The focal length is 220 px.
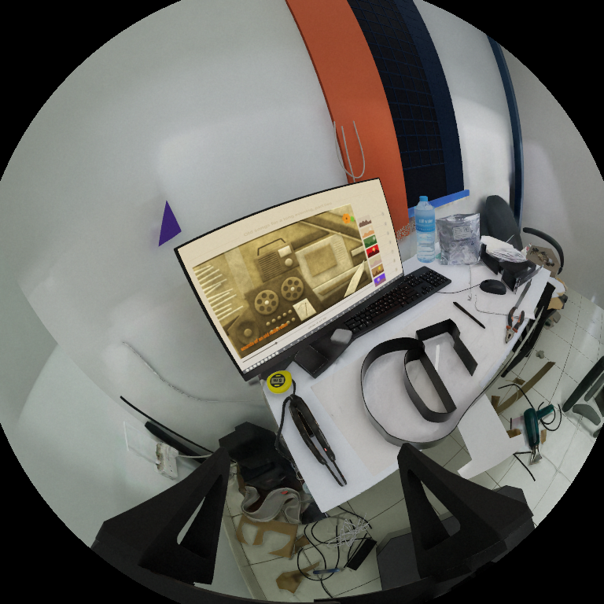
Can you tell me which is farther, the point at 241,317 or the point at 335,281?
the point at 335,281

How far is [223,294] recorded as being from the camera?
0.405 m

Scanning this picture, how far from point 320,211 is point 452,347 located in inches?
18.60

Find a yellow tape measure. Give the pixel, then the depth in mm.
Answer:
(283,384), 521 mm

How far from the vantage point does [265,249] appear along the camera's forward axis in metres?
0.424

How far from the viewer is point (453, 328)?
0.496 metres

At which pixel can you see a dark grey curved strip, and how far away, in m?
(432, 393), 0.413 m

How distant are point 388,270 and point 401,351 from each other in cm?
22.3

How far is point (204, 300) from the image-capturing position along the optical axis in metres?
0.390

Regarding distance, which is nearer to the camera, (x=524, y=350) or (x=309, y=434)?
(x=309, y=434)

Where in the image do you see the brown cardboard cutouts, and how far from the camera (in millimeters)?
[288, 553], 554 millimeters

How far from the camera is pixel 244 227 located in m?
0.397

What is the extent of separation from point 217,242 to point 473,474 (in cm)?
65.5

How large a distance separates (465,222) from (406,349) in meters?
0.628

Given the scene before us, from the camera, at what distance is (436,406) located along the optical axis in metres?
0.384

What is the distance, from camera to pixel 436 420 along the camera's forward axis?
0.352m

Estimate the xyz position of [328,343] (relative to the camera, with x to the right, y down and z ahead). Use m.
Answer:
(0.075, 0.118, 0.631)

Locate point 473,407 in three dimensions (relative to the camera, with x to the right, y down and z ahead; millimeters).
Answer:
(370, 228, 344)

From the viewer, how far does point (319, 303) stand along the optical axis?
504 millimetres

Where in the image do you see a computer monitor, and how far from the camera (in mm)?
[349,259], 518 mm

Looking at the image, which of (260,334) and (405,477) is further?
(260,334)
